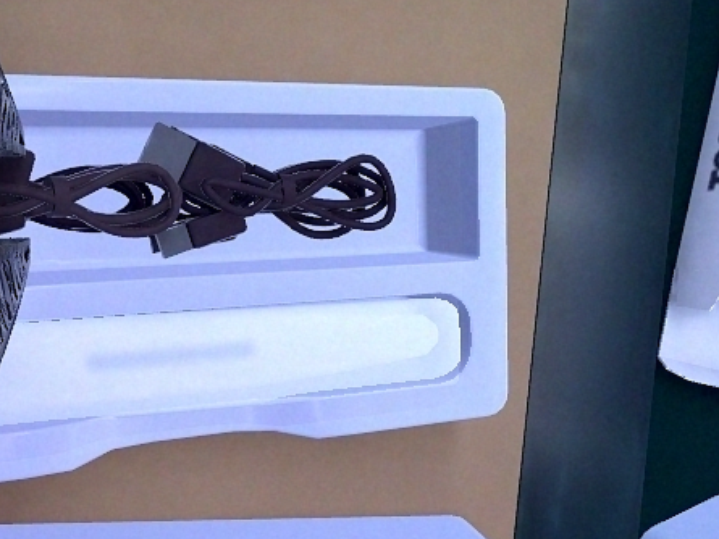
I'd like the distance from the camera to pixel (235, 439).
10.2 inches
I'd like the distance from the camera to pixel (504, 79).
11.4 inches
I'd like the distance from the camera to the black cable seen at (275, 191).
9.3 inches
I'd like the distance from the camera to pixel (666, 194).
12.6 inches
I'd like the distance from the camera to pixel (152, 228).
8.4 inches
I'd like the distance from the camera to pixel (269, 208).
9.4 inches
